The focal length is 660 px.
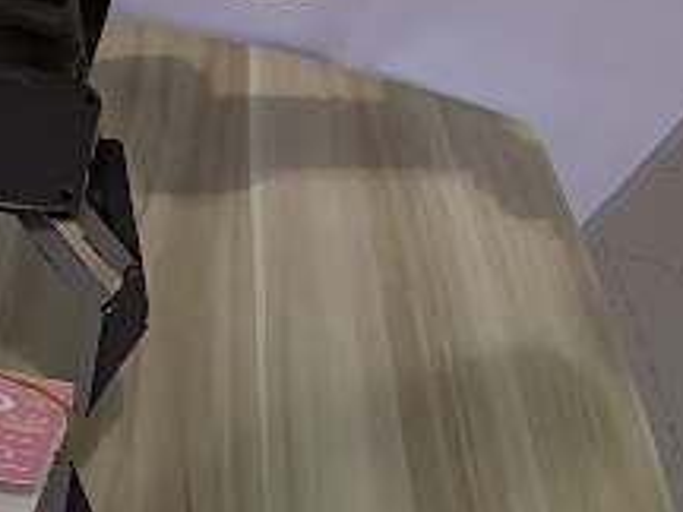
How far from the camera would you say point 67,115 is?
0.207 metres

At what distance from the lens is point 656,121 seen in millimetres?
650

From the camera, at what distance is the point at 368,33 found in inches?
21.40

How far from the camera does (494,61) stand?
0.578 meters

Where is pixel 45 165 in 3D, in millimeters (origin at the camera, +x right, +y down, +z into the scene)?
(-99, -32, 204)

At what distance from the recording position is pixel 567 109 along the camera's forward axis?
630mm

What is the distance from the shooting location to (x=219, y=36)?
20.83 inches

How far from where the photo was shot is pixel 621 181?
725 mm

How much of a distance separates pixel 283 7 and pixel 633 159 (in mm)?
431

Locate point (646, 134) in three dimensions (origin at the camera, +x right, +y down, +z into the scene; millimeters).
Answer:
(335, -140, 664)

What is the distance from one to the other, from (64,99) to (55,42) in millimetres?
27

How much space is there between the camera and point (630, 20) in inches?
21.45

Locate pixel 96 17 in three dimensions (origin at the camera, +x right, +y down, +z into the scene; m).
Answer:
(-0.113, -0.113, 0.278)

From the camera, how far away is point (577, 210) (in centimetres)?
76.2
